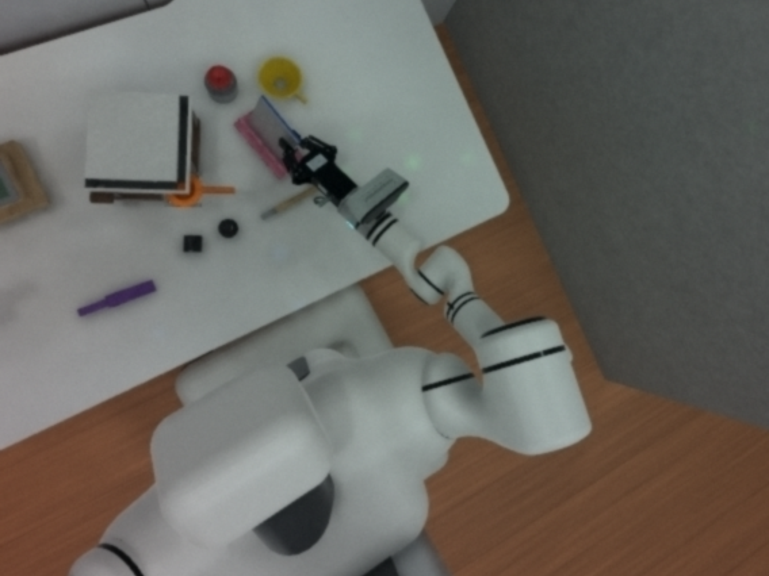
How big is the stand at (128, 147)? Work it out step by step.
Real span ≈ 18.0 cm
Opposite edges: (86, 146), (200, 151)
Span in pixels = √((200 - 86)² + (151 - 146)²) = 114 px
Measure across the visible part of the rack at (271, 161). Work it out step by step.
Real span ≈ 12.7 cm
Opposite edges: (242, 116), (279, 179)
Span in pixels = √((279 - 242)² + (179 - 116)²) = 73 px
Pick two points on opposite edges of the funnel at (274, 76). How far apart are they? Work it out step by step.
Real span ≈ 7.2 cm
Opposite edges: (258, 73), (301, 82)
Span in pixels = √((301 - 258)² + (82 - 73)²) = 44 px
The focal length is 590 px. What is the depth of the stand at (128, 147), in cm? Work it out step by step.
Depth = focal length · real span / span in pixels = 590 · 18.0 / 114 = 93.2 cm
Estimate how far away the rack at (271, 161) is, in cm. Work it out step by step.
Depth = focal length · real span / span in pixels = 590 · 12.7 / 73 = 102.6 cm
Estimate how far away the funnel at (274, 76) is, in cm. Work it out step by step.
Depth = focal length · real span / span in pixels = 590 · 7.2 / 44 = 96.5 cm
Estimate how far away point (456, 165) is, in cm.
112.8
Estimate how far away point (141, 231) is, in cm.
97.5
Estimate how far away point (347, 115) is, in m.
1.083
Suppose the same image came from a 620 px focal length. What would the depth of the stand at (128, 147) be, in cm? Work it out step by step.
Depth = focal length · real span / span in pixels = 620 · 18.0 / 114 = 97.9 cm
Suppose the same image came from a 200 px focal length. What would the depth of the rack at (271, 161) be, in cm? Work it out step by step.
Depth = focal length · real span / span in pixels = 200 · 12.7 / 73 = 34.8 cm
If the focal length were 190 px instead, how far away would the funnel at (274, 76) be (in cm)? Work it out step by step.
Depth = focal length · real span / span in pixels = 190 · 7.2 / 44 = 31.1 cm
